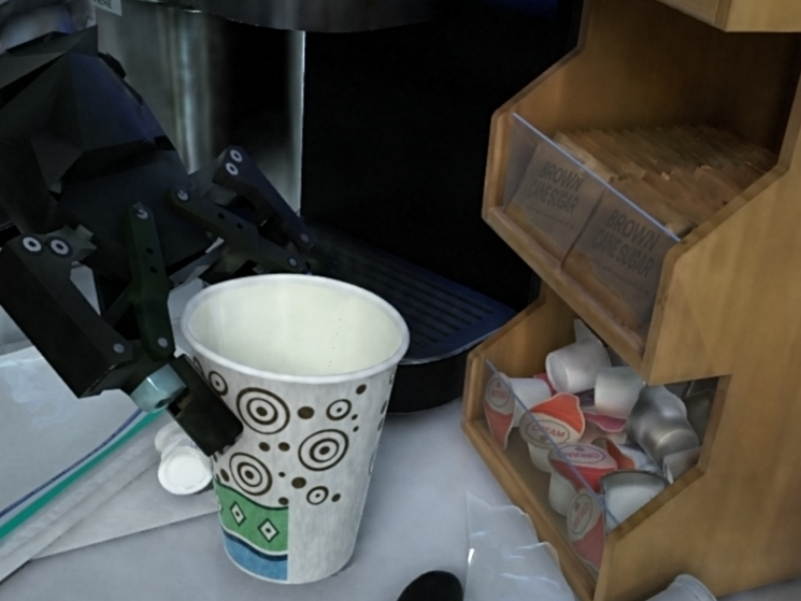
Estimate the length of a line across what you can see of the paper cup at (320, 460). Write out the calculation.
True span ≈ 13.1 cm
Edge pixels: (282, 274), (342, 566)
Apparent span = √((342 − 282)² + (566 − 274)²) = 298 px
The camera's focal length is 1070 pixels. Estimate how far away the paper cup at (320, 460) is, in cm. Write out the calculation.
Distance = focal length × true span ÷ apparent span = 1070 × 13.1 ÷ 298 = 47.0 cm
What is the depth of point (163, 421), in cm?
59.0
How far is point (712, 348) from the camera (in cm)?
42.7
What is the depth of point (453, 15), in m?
0.612
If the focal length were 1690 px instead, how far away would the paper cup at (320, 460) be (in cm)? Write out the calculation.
Distance = focal length × true span ÷ apparent span = 1690 × 13.1 ÷ 298 = 74.3 cm
